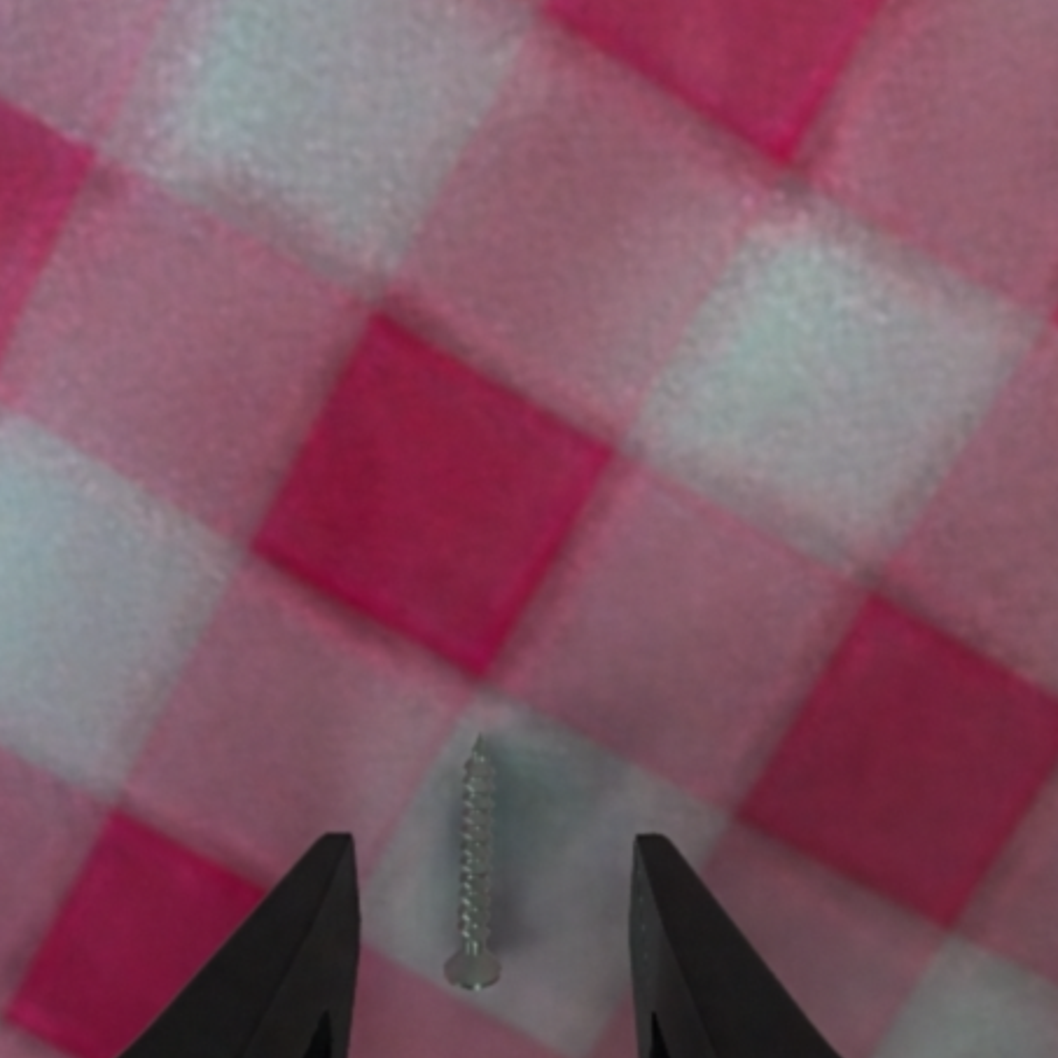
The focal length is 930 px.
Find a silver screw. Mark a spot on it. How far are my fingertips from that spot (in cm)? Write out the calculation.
Where the fingertips would meet: at (494, 880), depth ≈ 9.3 cm
Silver screw: at (463, 965), depth ≈ 10.2 cm
Forward = object depth - fingertip depth = 10.2 - 9.3 = 0.9 cm
Right of the fingertips ≈ -0.4 cm
Down from the fingertips ≈ 1.3 cm
Total distance = √(forward² + right² + down²) = √(0.9² + (-0.4)² + 1.3²) = 1.6 cm
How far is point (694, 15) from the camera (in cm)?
9.3
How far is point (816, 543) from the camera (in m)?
0.103
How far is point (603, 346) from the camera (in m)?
0.100
